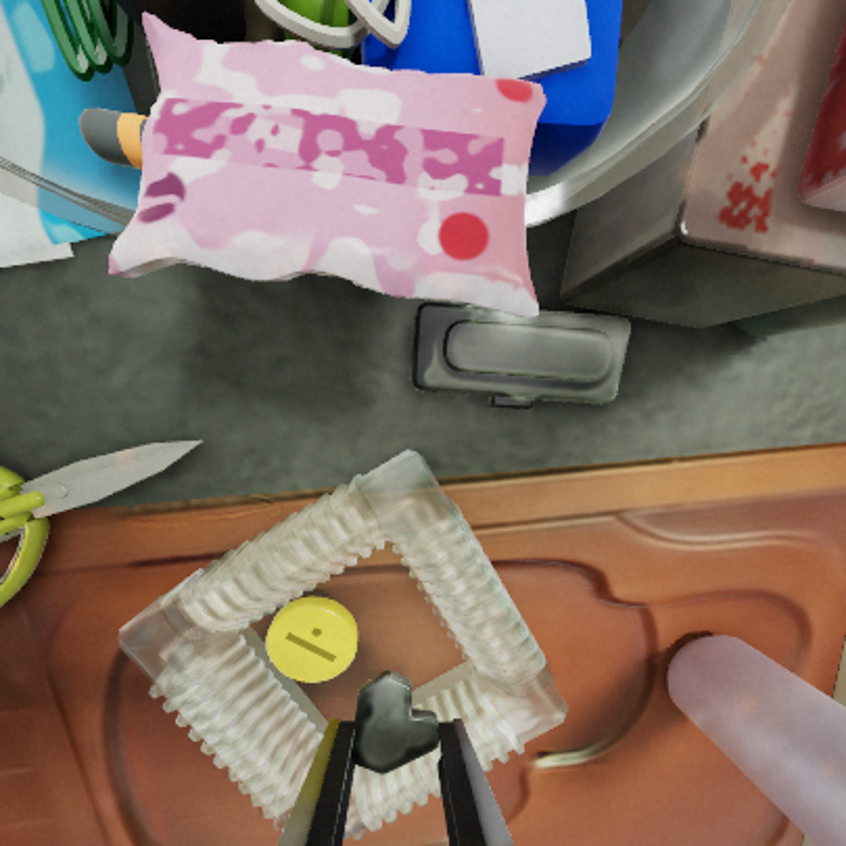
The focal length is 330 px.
wrist view, fingers at the yellow round disc at 299,650, up or down?
(a) up
(b) down
(a) up

How far is the yellow round disc at 299,650 beyond where the jaws currently end, along the gripper axis? Report lengths in inches.
0.4 in.

Is it a move to the right to line the TCP up with the yellow round disc at 299,650?
(a) Yes
(b) No
(b) No

